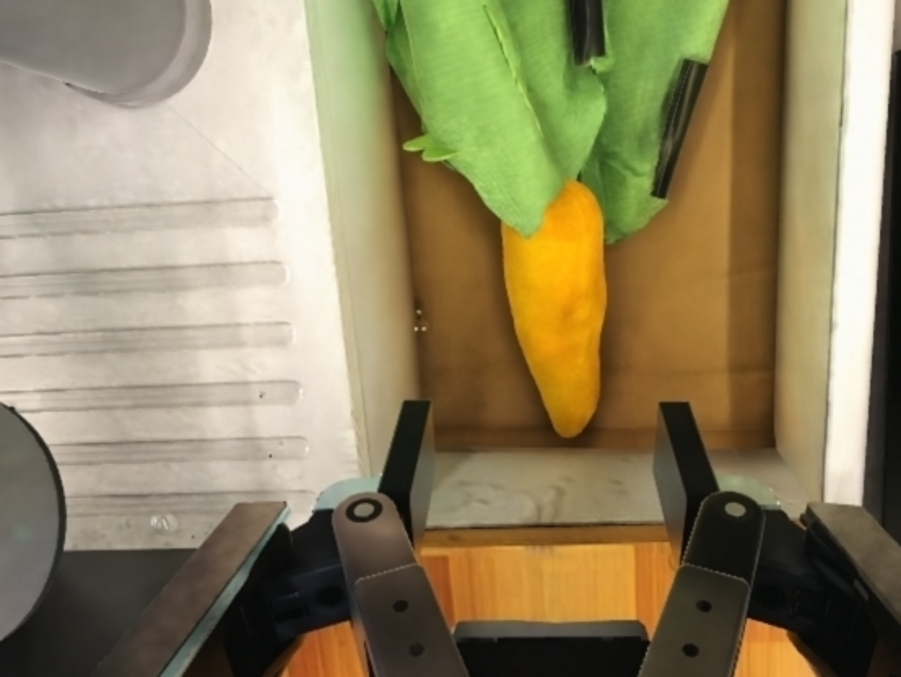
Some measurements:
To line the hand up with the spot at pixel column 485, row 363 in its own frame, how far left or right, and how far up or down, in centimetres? Left by 2.3 cm, down by 5.0 cm.
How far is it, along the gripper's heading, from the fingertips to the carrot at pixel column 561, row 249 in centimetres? Roughly 8.5 cm.
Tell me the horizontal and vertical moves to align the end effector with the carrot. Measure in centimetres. Right by 0.7 cm, up by 1.7 cm.
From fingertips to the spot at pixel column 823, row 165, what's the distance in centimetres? Roughly 12.4 cm.
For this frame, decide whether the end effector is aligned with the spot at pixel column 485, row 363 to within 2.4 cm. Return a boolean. False
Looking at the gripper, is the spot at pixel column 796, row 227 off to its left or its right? Right.
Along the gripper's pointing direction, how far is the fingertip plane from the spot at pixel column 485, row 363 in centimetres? Roughly 12.7 cm.
